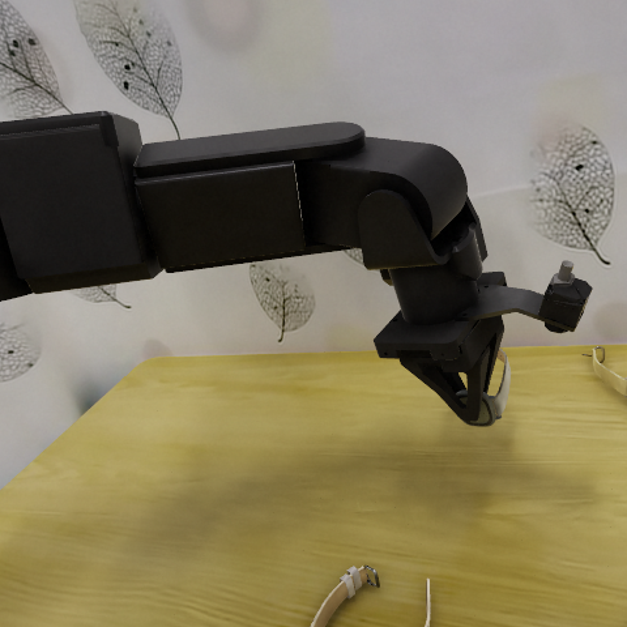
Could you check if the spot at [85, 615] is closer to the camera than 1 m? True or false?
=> True
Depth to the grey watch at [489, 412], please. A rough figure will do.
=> 0.47 m
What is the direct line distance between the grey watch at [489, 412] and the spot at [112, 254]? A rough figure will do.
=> 0.29 m
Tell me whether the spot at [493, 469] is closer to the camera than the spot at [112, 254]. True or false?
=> False
